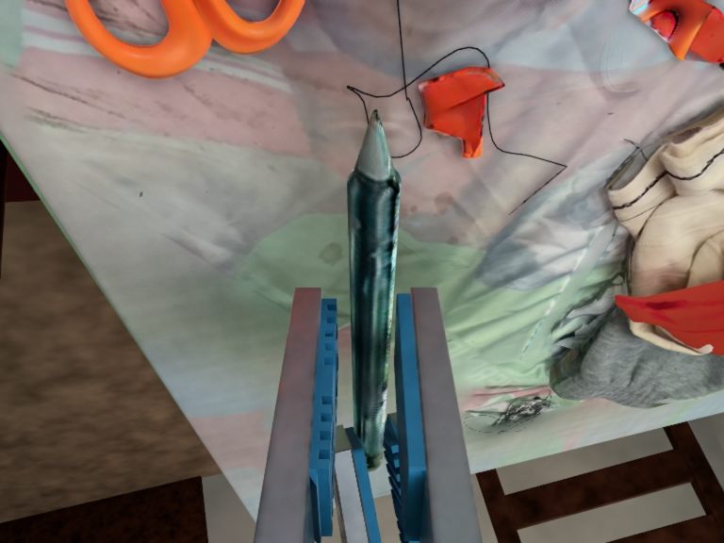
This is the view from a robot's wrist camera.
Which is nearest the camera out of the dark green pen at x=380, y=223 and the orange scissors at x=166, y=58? the dark green pen
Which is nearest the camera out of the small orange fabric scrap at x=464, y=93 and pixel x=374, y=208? pixel x=374, y=208
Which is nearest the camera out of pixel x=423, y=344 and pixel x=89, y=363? pixel x=423, y=344
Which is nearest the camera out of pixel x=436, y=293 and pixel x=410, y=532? pixel x=410, y=532
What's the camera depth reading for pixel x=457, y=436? about 11.8 centimeters
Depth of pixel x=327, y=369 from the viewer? about 13.3 centimeters
